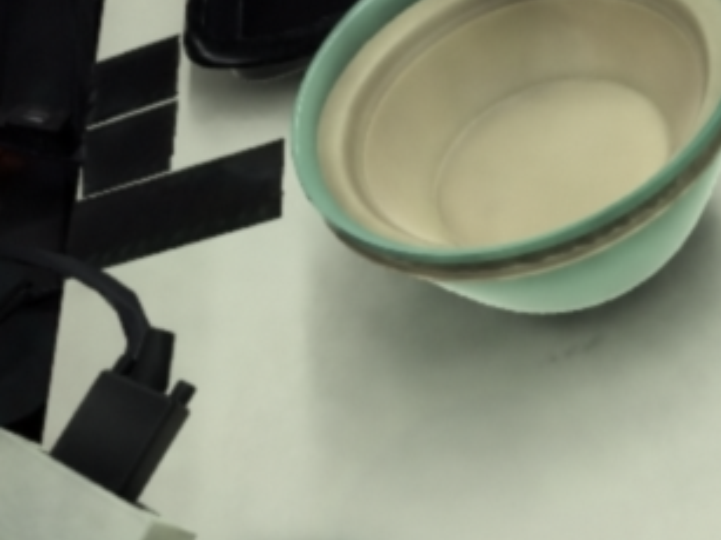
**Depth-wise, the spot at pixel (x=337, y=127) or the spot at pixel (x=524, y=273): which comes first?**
The spot at pixel (x=524, y=273) sits closer.

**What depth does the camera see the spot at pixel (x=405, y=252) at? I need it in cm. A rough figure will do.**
Depth: 43 cm.

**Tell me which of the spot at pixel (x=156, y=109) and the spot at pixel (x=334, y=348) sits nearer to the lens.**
The spot at pixel (x=334, y=348), it seems.

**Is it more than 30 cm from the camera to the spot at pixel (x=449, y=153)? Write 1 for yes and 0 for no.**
1

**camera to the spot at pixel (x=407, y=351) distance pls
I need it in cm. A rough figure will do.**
Roughly 52 cm.

